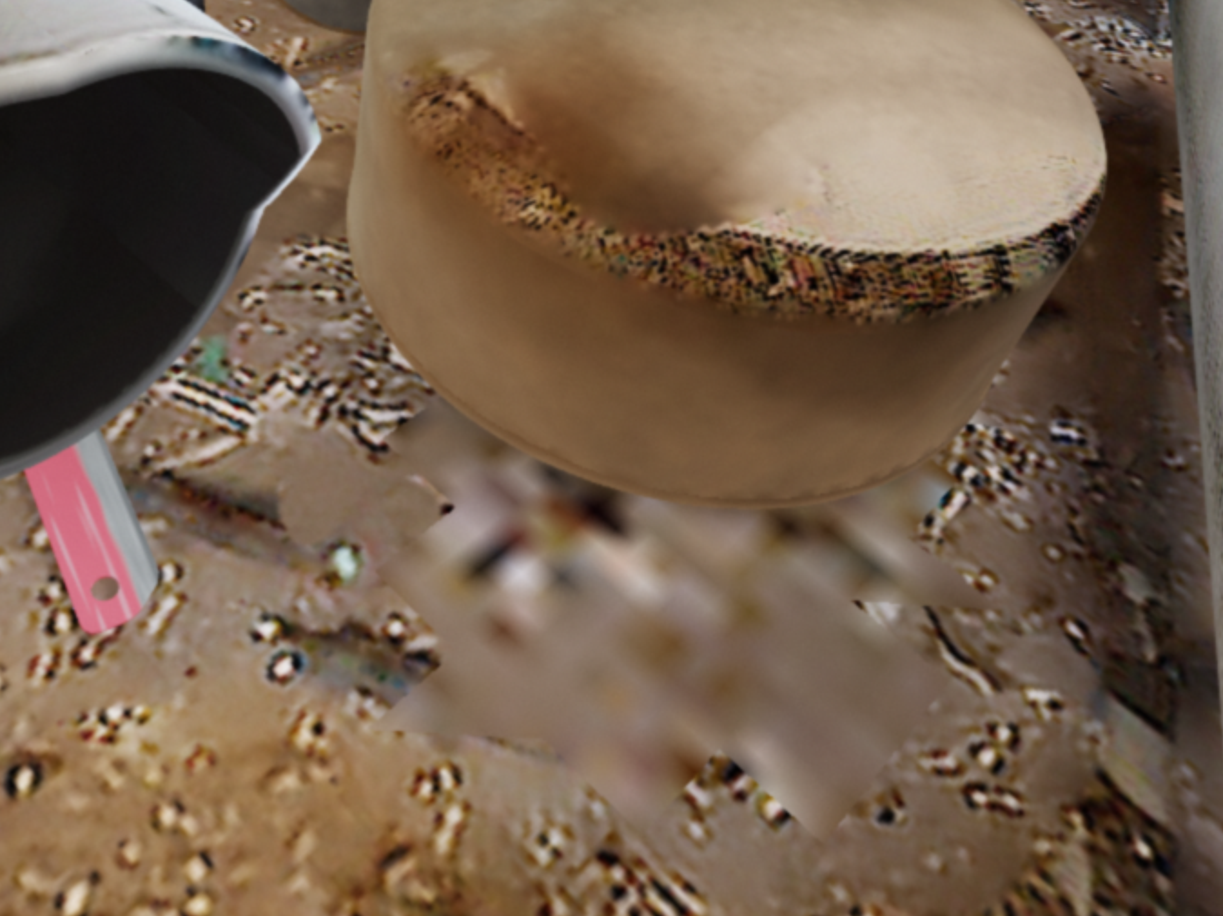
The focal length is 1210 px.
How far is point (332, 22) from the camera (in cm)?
37.6
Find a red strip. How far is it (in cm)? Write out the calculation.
Location: (117, 545)
Edge pixels: (52, 549), (135, 516)
Size in pixels = √((135 − 52)² + (549 − 516)²) = 89 px
True size ≈ 1.8 cm
Distance from the camera = focal length × true size ÷ size in pixels = 1210 × 1.8 ÷ 89 = 24.5 cm
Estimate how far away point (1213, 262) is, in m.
0.28
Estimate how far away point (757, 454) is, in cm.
26.8
